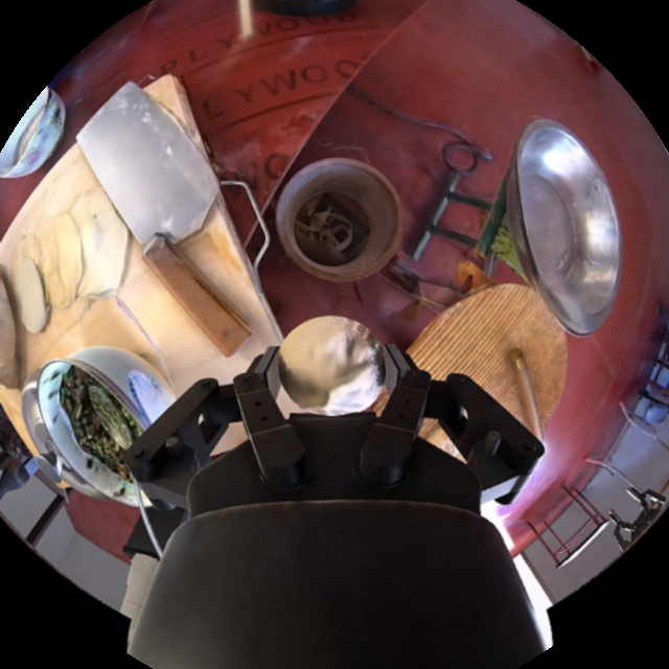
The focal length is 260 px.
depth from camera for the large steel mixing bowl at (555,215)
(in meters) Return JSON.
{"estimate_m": 0.347}
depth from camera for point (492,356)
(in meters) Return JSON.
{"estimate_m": 0.357}
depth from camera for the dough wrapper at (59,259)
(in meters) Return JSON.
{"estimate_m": 0.159}
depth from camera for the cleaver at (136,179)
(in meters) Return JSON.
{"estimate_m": 0.157}
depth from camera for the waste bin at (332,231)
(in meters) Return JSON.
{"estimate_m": 0.543}
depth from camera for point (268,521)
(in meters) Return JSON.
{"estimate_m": 0.026}
